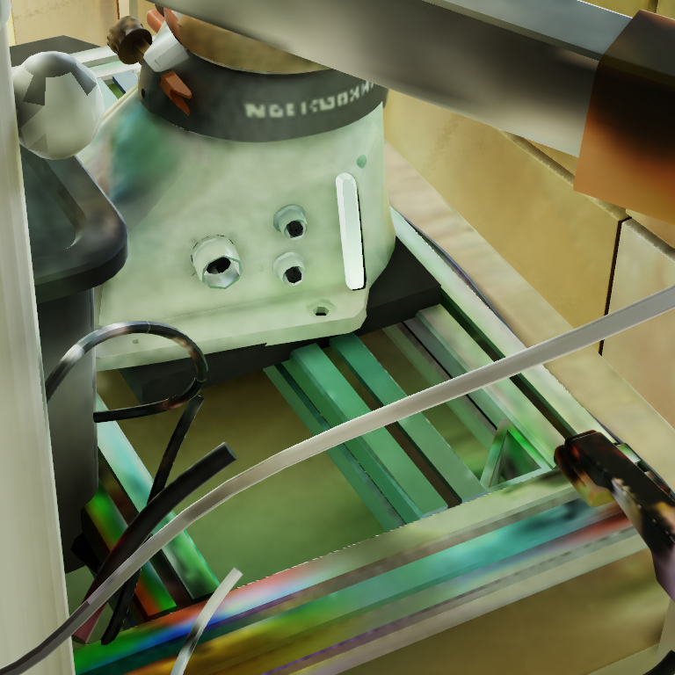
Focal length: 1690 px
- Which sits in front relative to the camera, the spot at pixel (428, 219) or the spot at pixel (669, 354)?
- The spot at pixel (428, 219).
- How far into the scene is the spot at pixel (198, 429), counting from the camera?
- About 92.2cm.
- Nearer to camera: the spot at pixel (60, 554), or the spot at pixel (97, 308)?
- The spot at pixel (60, 554).
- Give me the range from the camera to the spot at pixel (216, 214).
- About 86.7cm.
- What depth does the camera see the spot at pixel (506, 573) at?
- About 81.1cm.
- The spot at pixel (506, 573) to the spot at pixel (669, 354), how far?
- About 49.4cm.
